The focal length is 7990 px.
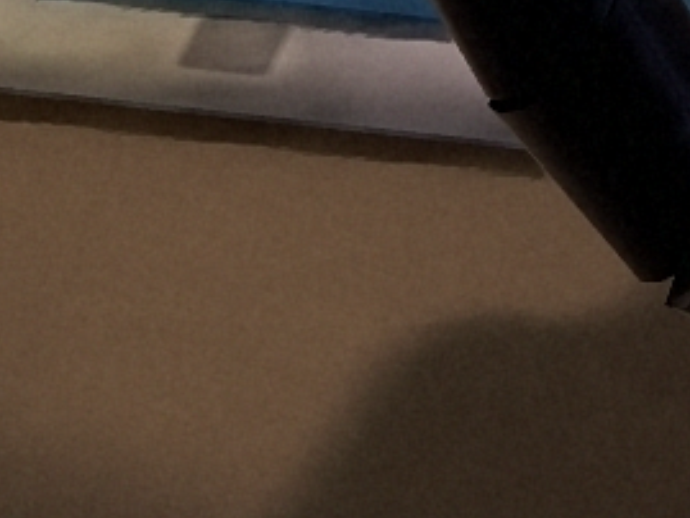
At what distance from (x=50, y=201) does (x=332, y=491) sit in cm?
4.3

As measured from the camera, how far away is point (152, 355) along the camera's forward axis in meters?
0.560

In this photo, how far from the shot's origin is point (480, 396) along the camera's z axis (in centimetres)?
55.4

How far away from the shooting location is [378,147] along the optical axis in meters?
0.582

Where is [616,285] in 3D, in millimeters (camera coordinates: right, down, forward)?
(19, 2, 566)

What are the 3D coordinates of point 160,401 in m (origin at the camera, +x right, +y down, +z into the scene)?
(-0.013, 0.010, 0.555)

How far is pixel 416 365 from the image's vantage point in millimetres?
558

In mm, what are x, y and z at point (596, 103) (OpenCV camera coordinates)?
(11, -7, 358)

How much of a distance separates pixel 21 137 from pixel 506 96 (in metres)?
0.228

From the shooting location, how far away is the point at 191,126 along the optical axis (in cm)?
58.5

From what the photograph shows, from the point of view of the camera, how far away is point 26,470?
1.797 feet

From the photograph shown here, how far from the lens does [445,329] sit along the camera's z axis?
22.12 inches

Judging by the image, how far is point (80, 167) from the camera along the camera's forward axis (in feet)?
1.906

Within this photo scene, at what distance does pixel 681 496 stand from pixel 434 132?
4.6 cm

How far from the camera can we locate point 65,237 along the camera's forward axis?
573mm
